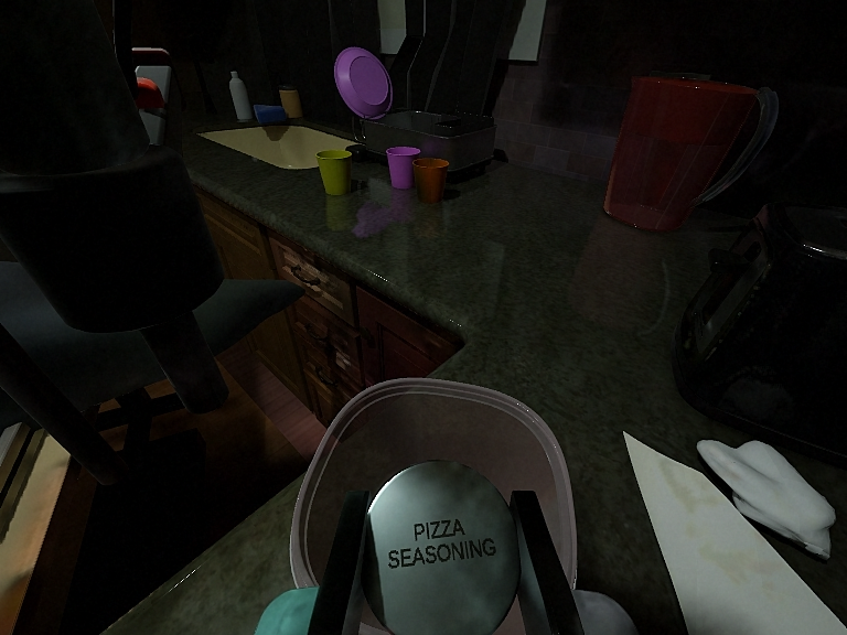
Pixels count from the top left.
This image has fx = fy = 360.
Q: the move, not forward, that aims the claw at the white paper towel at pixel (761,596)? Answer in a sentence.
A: To line the gripper up with the white paper towel, it should move 21.7 centimetres to the right and 16.2 centimetres down.
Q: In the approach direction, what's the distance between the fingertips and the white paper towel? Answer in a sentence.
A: Along the tool axis, the white paper towel sits beyond the tool tip by 7.2 centimetres.
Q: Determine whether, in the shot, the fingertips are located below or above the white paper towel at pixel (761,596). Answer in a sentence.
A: The fingertips appear above the white paper towel at pixel (761,596) in the shot.
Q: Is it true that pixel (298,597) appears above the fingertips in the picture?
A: No.
